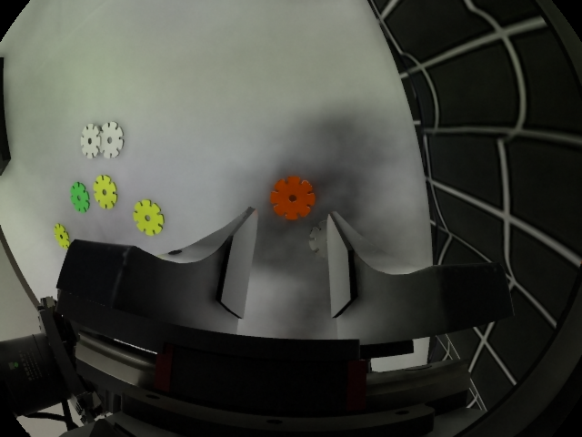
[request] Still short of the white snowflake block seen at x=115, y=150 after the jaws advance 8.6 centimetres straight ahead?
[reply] No
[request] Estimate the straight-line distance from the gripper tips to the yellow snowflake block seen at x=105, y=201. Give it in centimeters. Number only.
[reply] 17.0
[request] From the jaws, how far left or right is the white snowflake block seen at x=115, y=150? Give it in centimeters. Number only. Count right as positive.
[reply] -14.9
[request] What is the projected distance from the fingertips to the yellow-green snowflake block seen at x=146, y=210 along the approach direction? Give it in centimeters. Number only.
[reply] 0.9
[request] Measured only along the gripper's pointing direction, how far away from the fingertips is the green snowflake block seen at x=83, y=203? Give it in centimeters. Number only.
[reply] 1.1
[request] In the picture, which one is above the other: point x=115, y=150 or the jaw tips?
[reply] Point x=115, y=150
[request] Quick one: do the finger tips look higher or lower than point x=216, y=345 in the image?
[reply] Higher
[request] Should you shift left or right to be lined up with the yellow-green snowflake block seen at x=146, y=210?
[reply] left
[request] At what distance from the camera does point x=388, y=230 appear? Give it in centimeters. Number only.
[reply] 18.0
